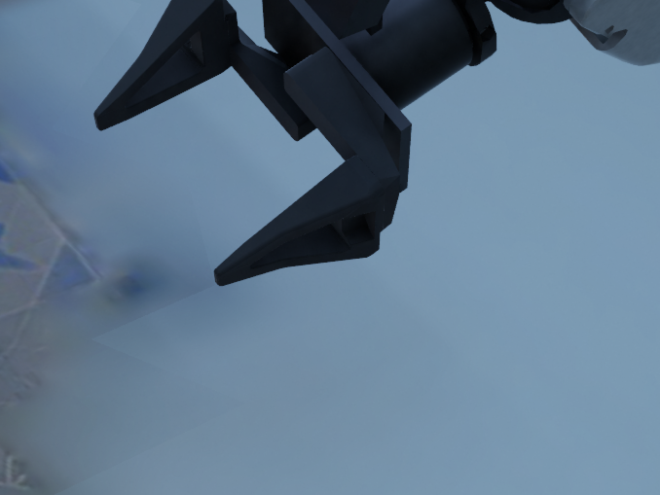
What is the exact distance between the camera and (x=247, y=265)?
2.925ft

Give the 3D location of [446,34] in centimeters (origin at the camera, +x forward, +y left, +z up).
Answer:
(91.5, -5.1, 9.4)

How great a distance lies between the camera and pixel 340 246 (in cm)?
91.8

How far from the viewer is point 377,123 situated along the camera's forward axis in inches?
34.95

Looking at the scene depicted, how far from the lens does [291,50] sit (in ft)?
3.11

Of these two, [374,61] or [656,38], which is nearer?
[374,61]

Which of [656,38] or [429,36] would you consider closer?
[429,36]

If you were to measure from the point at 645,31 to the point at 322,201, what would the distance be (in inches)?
8.49

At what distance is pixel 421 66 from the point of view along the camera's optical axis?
0.92 meters

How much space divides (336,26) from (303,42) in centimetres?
8.6

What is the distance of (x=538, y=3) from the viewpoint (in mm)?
957

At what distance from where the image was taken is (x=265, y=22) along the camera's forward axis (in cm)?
95.9

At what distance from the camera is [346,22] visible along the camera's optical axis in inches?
32.92

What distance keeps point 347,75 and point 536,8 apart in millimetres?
117

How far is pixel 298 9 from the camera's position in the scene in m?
0.91

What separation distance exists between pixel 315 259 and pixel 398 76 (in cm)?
8.8

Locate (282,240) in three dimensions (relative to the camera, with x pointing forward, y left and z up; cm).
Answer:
(88.6, 2.0, 0.3)

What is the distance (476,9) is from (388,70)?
49 mm

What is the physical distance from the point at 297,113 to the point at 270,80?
0.83 inches

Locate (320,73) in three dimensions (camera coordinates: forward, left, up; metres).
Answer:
(0.894, 0.004, 0.075)
